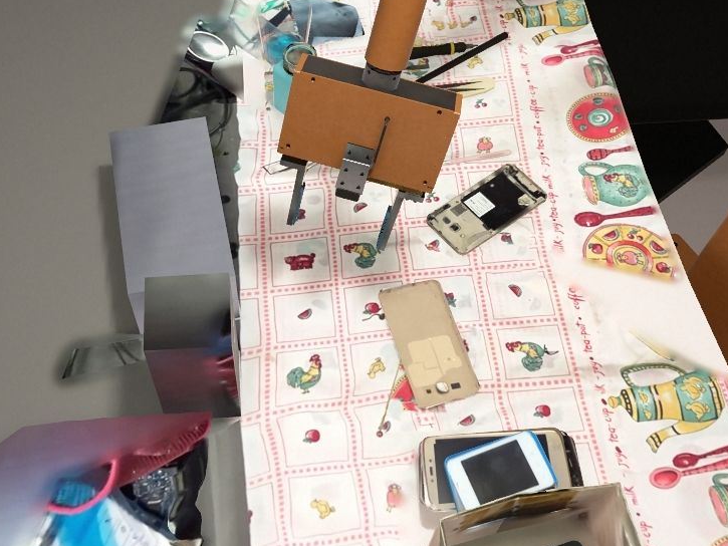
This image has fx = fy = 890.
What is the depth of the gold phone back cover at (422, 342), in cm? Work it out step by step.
Physical span ≈ 7.7 cm
Edge pixels: (397, 352), (458, 330)
Span in pixels = √((458 − 397)² + (352 − 330)²) = 65 px
Distance from the camera = focal length × physical span ÷ span in pixels = 890 × 7.7 ÷ 65 = 105.4 cm
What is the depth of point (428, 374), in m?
1.010
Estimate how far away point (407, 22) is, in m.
0.774
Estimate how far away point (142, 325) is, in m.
1.042
